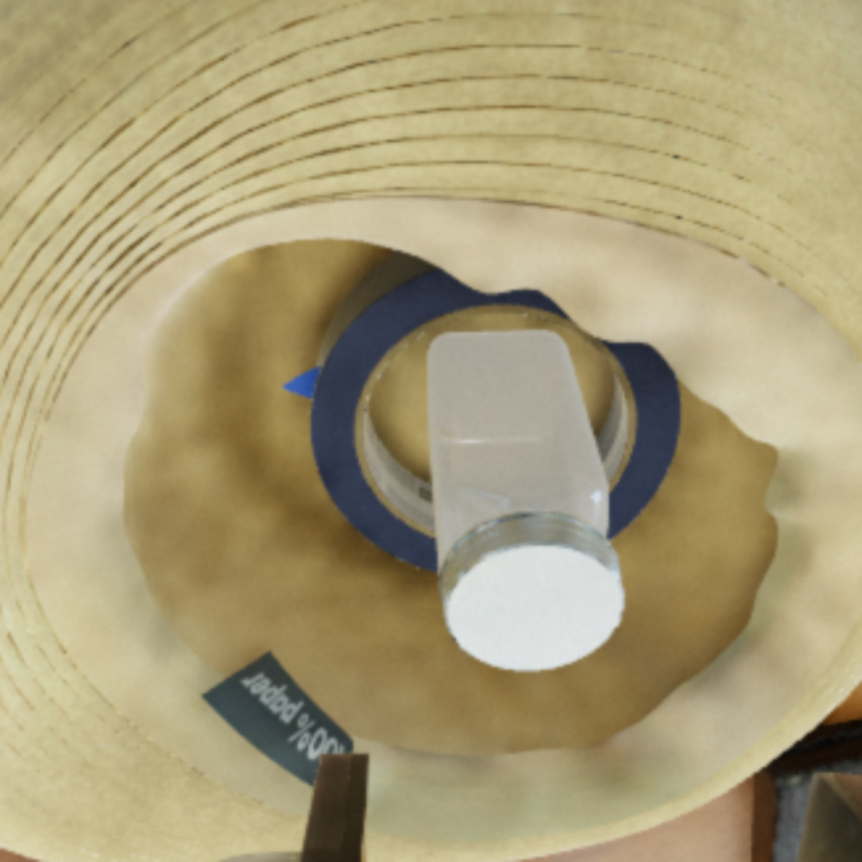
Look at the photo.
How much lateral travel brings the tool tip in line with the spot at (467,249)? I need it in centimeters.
The lateral shift required before the jaws line up with the spot at (467,249) is 1.3 centimeters left.

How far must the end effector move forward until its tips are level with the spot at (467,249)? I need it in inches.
Measured along the approach axis, the fingertips are short of the spot at (467,249) by 3.0 inches.

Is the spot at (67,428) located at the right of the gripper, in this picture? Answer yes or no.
no

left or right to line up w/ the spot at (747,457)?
The spot at (747,457) lies to the gripper's right.

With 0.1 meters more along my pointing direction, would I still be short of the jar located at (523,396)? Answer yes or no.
yes

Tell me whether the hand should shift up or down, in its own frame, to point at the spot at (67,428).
To aim directly at the spot at (67,428), the end effector must shift, in its own frame, up.

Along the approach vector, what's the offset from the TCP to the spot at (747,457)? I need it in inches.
Along the tool axis, the spot at (747,457) sits beyond the tool tip by 7.0 inches.

